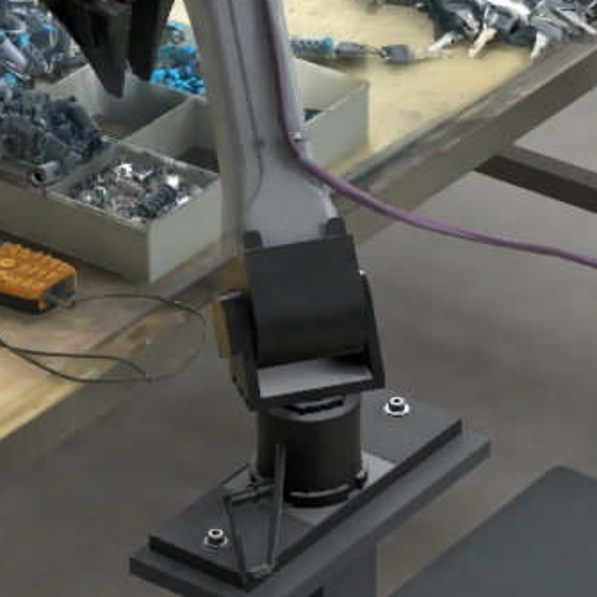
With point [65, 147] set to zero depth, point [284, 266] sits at -0.33m.
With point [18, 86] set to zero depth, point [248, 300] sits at -0.50m.
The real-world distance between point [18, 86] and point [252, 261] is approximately 0.55m.
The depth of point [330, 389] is 2.08m.
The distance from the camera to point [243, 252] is 2.05m.
